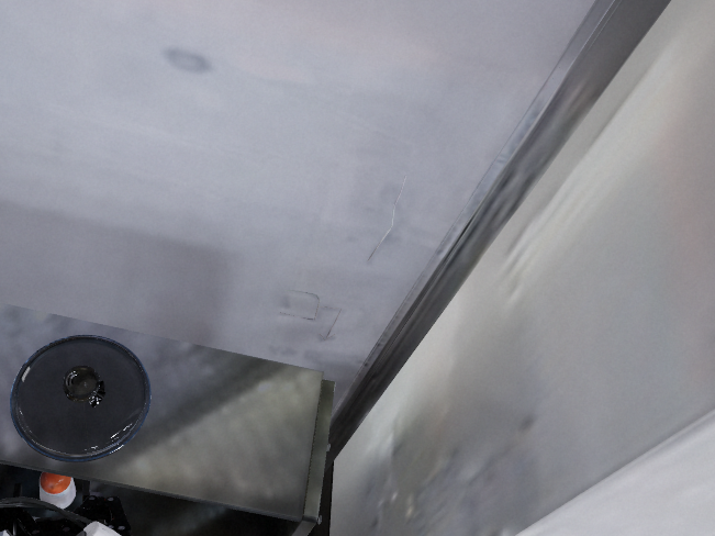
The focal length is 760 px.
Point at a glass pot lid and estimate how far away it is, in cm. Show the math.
Location: (107, 408)
Edges: (9, 398), (150, 398)
Apparent span = 150 - 9 = 141 px
Real span ≈ 12.2 cm
Depth = focal length × real span / apparent span = 760 × 12.2 / 141 = 65.8 cm
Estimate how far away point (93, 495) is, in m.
0.745
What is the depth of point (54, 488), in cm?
74.8
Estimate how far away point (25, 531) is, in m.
0.680
